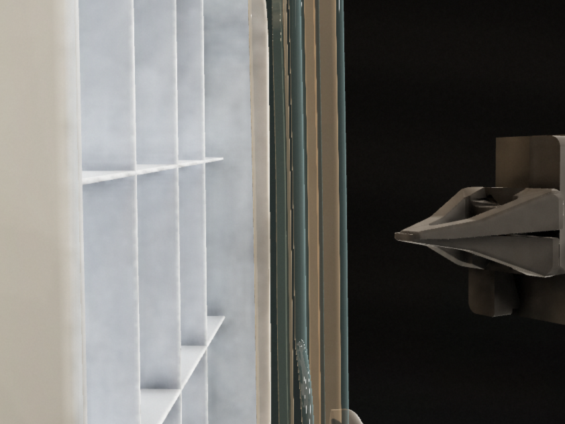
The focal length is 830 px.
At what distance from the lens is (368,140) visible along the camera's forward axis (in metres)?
1.31

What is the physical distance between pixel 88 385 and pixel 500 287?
290mm

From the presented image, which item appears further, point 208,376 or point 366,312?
point 366,312

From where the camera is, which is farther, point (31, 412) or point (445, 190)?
point (445, 190)

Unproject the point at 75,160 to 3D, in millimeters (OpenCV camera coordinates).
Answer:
(-24, -6, 98)

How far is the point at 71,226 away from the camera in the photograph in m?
0.10

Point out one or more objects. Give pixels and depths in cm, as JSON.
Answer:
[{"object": "clear plastic box lid", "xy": [285, 7], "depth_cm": 9.3}]

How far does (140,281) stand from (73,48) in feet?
0.65

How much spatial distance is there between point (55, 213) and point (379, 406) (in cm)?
135.9

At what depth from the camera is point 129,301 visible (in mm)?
225

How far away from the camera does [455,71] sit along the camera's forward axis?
124.4 centimetres

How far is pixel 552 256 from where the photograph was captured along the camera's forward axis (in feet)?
1.36

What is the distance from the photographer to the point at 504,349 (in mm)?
1377

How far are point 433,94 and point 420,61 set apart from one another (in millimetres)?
55

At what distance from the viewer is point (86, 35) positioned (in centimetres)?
22.0

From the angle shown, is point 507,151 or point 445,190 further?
point 445,190

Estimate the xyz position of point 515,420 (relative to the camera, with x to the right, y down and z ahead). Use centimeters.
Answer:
(38.7, 34.7, 137.5)

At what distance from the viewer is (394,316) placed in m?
1.36
